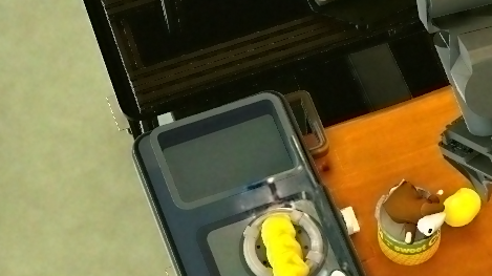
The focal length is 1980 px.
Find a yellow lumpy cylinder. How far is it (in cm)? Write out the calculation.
Pixel: (275, 232)
Endpoints: (267, 256), (299, 244)
Size in pixels = √((299 − 267)² + (256 − 244)²) = 34 px
Real size ≈ 3.6 cm
Depth = focal length × real size ÷ size in pixels = 1980 × 3.6 ÷ 34 = 209.6 cm
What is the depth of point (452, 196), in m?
2.11
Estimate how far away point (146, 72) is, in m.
2.23
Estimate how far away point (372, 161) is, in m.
2.16
